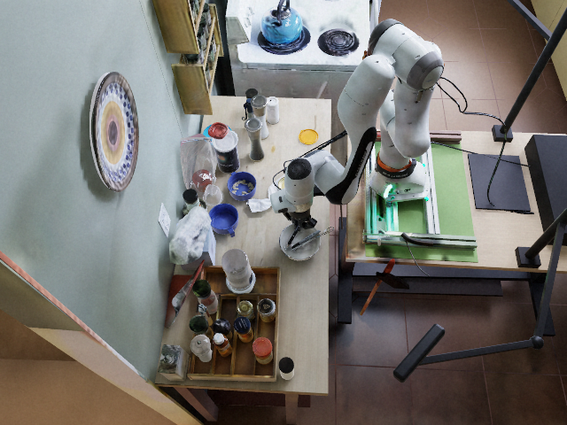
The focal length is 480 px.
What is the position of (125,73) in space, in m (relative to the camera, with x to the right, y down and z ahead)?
(-0.387, -0.341, 1.185)

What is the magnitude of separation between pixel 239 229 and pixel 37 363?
143.3 centimetres

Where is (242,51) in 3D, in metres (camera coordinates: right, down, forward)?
(-0.187, -0.731, 2.201)

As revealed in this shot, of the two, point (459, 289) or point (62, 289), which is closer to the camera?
point (62, 289)

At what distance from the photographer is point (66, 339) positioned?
1049 millimetres

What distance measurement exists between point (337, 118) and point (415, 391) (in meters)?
1.383

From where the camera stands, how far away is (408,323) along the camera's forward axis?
8.089ft

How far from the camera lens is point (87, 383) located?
235.1 cm

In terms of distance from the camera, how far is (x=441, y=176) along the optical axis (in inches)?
74.37

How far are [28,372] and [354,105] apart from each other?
83.50 inches

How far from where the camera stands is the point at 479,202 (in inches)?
71.69

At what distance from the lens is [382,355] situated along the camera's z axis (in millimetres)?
2387

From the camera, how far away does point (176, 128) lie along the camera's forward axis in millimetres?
1674

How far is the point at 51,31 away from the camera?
2.750 feet

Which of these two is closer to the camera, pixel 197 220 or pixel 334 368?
pixel 197 220

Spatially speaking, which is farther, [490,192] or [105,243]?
[490,192]

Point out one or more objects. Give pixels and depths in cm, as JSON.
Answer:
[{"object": "lumpy white block", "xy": [187, 247], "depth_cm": 150.2}, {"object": "white shaker", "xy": [275, 111], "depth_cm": 192.5}, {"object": "blue round container", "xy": [229, 221], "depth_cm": 175.3}, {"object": "blue kettle", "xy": [291, 32], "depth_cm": 216.7}, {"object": "upturned jar", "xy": [238, 262], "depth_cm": 143.7}]

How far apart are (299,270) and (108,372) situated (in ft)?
2.211
